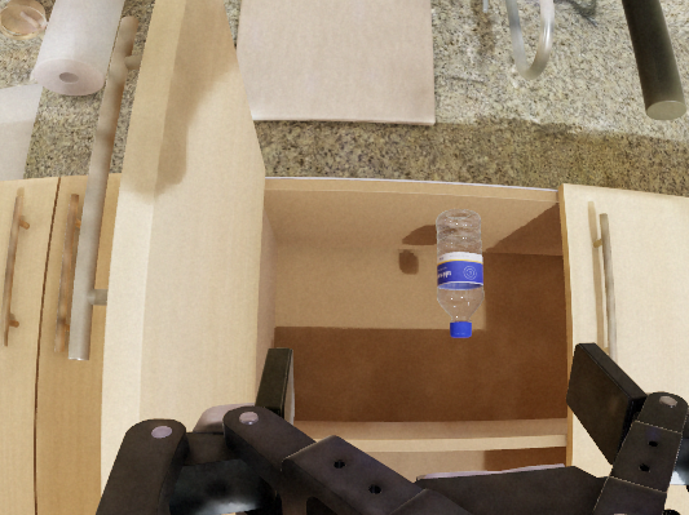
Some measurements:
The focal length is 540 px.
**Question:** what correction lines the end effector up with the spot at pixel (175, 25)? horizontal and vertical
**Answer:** left: 11.5 cm, then up: 12.8 cm

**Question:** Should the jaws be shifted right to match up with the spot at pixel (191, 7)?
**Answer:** no

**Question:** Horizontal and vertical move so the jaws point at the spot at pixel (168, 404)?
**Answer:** left: 11.8 cm, then down: 6.8 cm

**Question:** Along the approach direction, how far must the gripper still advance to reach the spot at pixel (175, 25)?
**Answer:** approximately 13.6 cm

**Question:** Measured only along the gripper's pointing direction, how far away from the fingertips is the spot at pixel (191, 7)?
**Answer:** approximately 15.7 cm

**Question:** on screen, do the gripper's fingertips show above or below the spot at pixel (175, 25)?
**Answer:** below

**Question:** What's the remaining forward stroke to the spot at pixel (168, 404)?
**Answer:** approximately 8.5 cm

